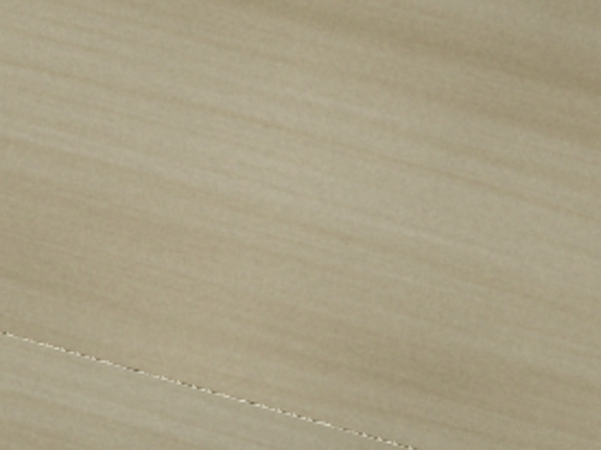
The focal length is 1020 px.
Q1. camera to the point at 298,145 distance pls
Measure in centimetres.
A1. 33.0 centimeters

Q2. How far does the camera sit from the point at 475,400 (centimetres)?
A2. 34.0 centimeters

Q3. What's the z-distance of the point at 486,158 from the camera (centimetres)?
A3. 32.0 centimeters

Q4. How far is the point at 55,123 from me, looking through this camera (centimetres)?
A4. 34.3 centimeters

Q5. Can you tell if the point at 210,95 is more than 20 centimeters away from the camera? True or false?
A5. True

